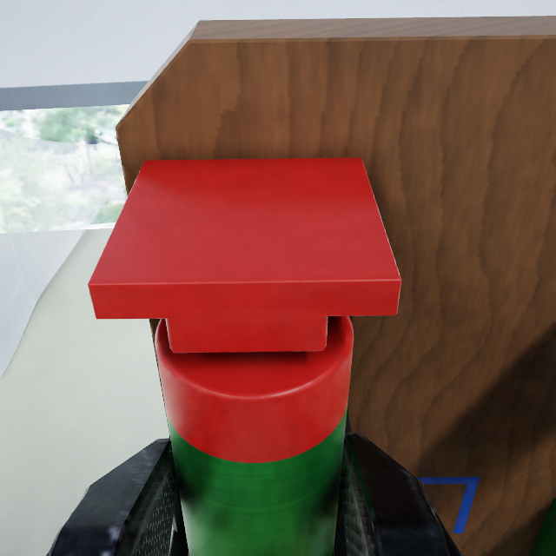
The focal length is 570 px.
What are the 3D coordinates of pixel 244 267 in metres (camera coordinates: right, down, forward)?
(-0.004, -0.001, 0.062)

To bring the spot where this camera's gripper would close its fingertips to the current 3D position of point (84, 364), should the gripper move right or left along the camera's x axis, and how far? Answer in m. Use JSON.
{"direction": "left", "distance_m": 0.152}

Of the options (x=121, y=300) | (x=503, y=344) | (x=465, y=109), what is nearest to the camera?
(x=121, y=300)

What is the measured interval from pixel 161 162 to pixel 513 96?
0.170ft

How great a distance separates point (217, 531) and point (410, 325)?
1.92 inches

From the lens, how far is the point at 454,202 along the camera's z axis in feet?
0.297

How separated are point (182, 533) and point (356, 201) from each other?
0.070m

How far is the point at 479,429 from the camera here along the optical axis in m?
0.121

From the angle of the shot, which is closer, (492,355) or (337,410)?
(337,410)

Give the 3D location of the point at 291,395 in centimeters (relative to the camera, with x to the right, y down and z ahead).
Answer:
(0.2, 1.3, 6.5)

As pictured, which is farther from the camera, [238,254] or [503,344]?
[503,344]

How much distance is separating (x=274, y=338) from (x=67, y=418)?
0.390 metres

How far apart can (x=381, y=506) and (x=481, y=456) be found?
0.069 m

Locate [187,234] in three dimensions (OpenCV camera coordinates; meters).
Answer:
(-0.011, -0.005, 0.068)

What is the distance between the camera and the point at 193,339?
0.064m

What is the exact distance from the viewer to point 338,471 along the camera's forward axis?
8.4 cm

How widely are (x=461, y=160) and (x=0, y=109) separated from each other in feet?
2.916

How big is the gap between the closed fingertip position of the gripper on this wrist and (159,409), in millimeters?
341

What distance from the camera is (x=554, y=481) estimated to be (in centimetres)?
13.1

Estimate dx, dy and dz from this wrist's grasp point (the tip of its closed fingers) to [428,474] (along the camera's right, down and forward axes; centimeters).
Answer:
(3.7, 1.7, 3.6)

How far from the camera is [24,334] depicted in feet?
1.601

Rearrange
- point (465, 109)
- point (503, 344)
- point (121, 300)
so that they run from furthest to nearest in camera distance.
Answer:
point (503, 344)
point (465, 109)
point (121, 300)

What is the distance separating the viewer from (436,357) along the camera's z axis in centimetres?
10.9

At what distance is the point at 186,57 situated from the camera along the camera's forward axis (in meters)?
0.078

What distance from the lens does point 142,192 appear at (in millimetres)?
77

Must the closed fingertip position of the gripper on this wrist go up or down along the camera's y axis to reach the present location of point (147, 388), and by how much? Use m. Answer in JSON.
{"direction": "down", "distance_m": 0.056}

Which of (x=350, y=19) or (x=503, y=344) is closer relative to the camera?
(x=350, y=19)
